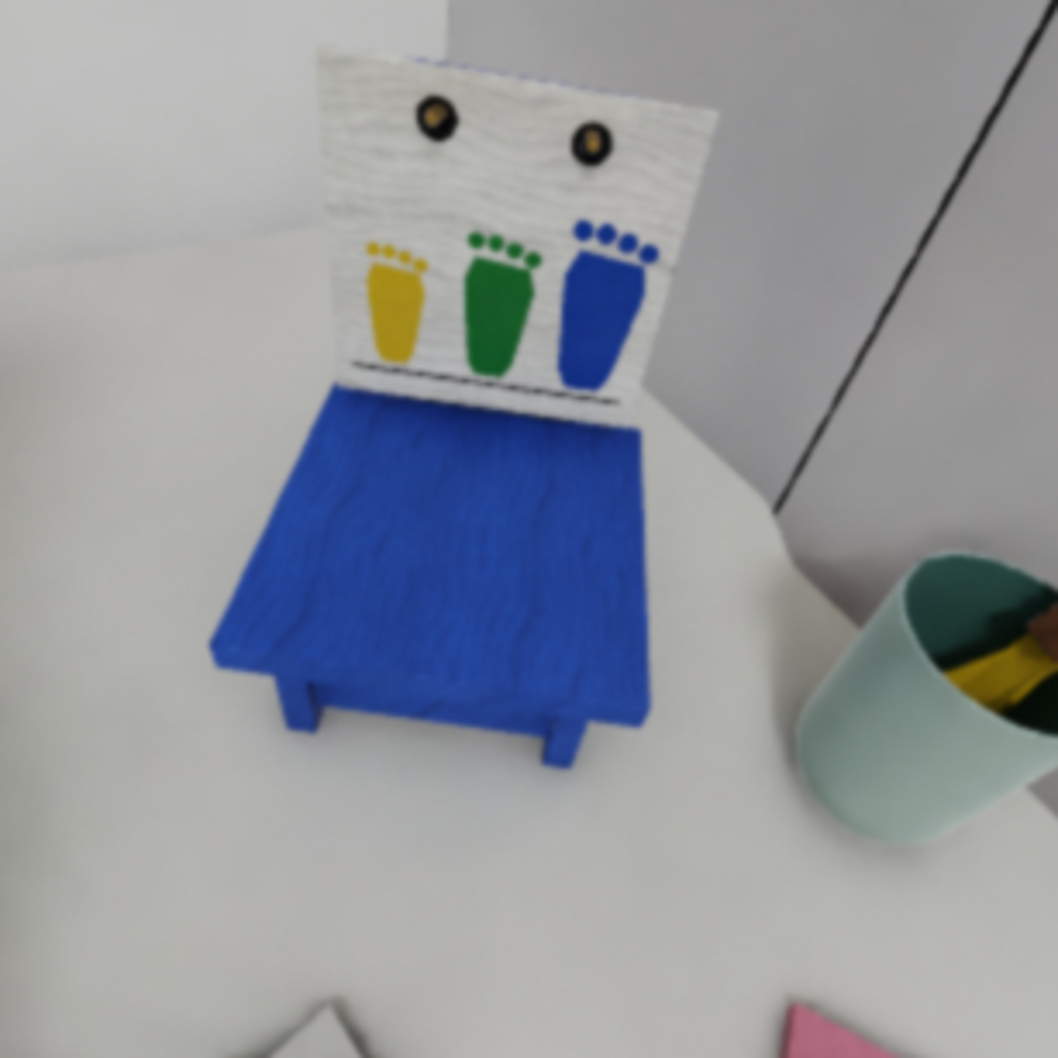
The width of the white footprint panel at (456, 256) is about 12.9 centimetres.
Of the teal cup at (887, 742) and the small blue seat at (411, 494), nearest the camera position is the teal cup.
